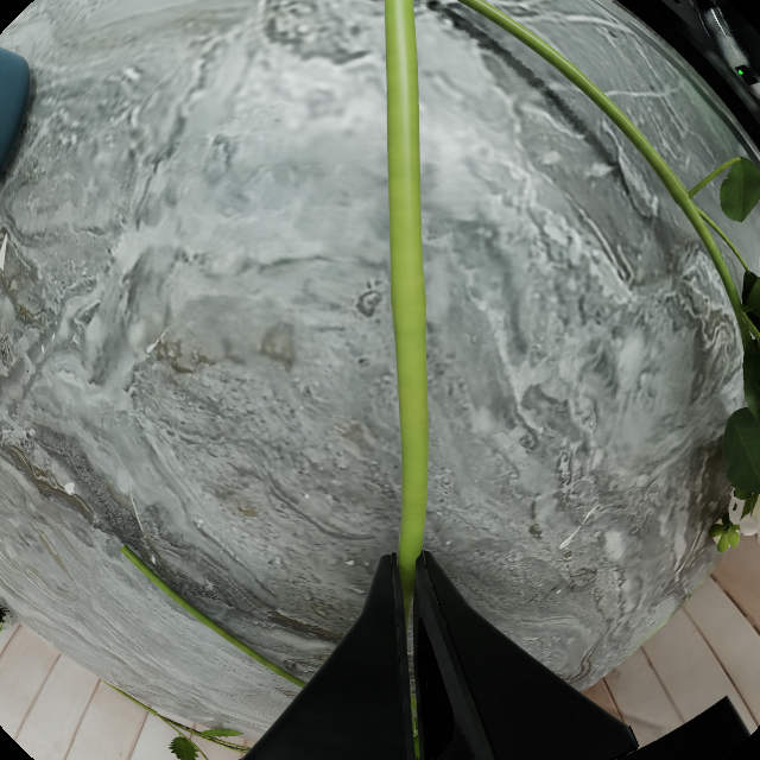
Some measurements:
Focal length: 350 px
How much should the end effector move right or left, up or down, and forward or back to get to the white peony stem at (740,420)? No need to be exact.
=> That's 6 in right, 2 in up and 0 in forward.
